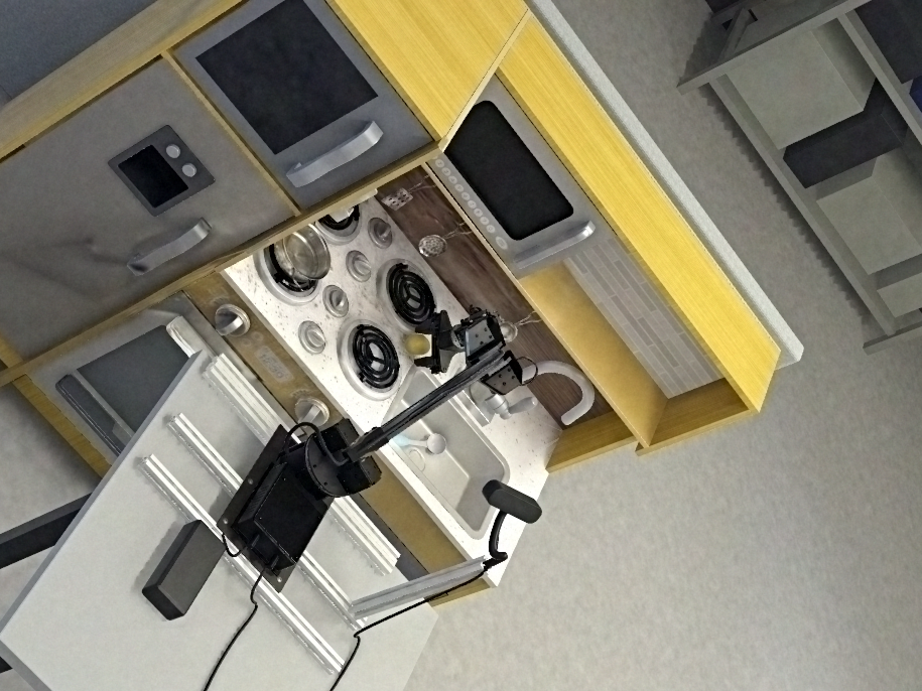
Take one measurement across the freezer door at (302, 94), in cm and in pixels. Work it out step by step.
True span ≈ 28.5 cm
Edge pixels: (235, 9), (366, 176)
Span in pixels = √((366 − 235)² + (176 − 9)²) = 212 px
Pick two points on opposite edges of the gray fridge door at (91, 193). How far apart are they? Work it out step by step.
True span ≈ 28.9 cm
Edge pixels: (50, 131), (154, 290)
Span in pixels = √((154 − 50)² + (290 − 131)²) = 190 px
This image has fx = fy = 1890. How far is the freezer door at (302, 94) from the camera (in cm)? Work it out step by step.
Depth = focal length × true span / span in pixels = 1890 × 28.5 / 212 = 254.1 cm
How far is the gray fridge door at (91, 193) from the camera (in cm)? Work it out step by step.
Depth = focal length × true span / span in pixels = 1890 × 28.9 / 190 = 287.5 cm
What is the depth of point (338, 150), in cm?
254.5
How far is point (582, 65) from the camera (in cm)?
292.2
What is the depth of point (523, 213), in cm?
284.2
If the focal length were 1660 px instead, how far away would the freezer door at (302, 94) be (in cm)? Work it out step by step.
Depth = focal length × true span / span in pixels = 1660 × 28.5 / 212 = 223.2 cm
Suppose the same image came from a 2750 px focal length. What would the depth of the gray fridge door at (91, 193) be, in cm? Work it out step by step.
Depth = focal length × true span / span in pixels = 2750 × 28.9 / 190 = 418.3 cm
